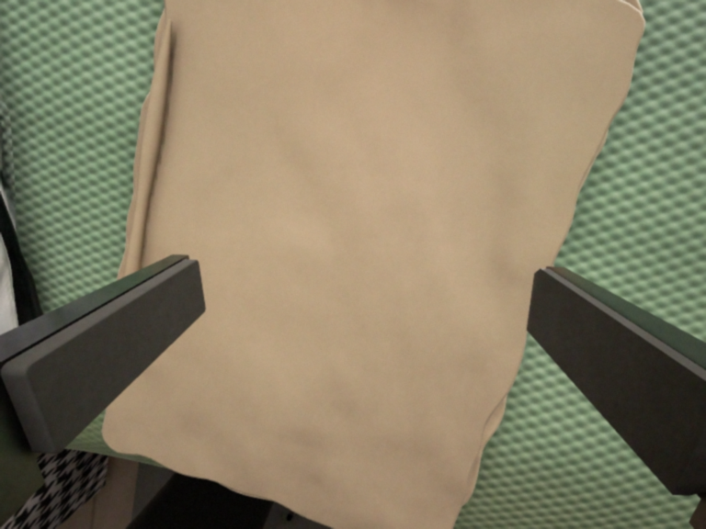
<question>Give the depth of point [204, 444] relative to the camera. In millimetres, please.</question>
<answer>182 millimetres</answer>
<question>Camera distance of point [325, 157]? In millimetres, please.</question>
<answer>151 millimetres</answer>
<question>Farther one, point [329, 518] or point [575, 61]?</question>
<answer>point [329, 518]</answer>
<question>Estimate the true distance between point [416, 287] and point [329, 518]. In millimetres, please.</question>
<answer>137 millimetres</answer>
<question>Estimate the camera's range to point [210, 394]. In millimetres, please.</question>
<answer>175 millimetres</answer>
